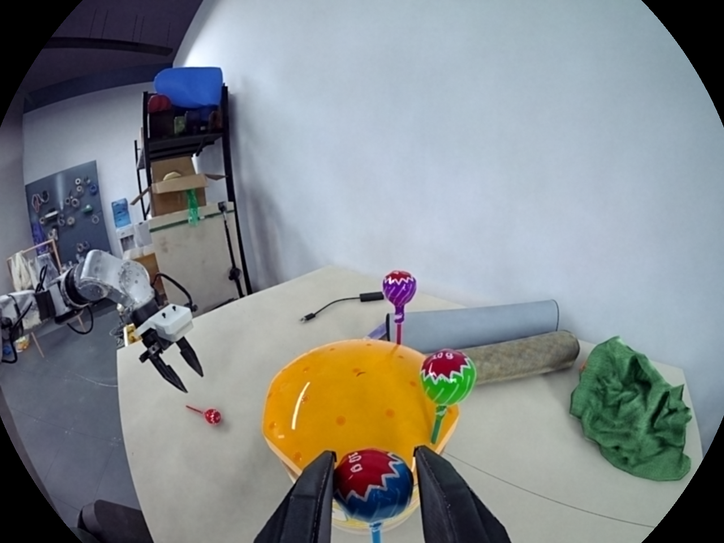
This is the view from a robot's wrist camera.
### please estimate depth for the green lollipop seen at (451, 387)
About 103 millimeters

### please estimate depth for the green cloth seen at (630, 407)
About 213 millimeters

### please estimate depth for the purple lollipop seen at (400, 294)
About 199 millimeters

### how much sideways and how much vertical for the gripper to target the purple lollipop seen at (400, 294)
25 millimeters to the right, 25 millimeters up

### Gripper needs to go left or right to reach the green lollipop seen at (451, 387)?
Right

